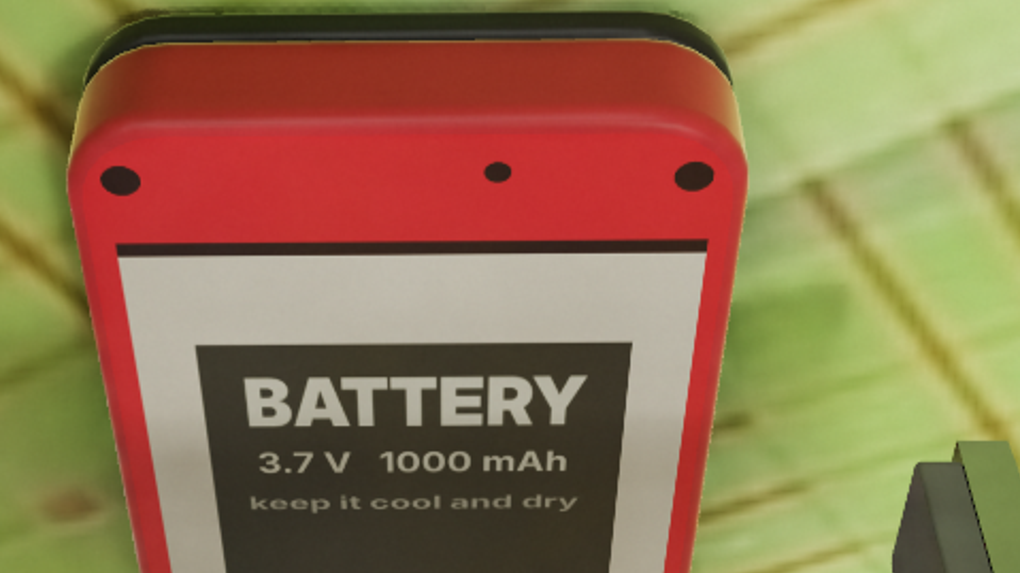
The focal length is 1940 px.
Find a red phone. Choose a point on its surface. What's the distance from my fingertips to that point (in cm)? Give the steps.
Where the fingertips would meet: at (410, 510), depth ≈ 13.9 cm
Red phone: at (478, 318), depth ≈ 13.8 cm
Ahead = object depth − fingertip depth = 13.8 − 13.9 = -0.1 cm
Right of the fingertips ≈ 0.5 cm
Down from the fingertips ≈ -1.4 cm
Total distance = √(ahead² + right² + down²) = √((-0.1)² + 0.5² + (-1.4)²) = 1.5 cm
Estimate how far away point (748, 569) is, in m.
0.181
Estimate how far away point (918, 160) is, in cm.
14.5
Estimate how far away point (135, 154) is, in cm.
12.7
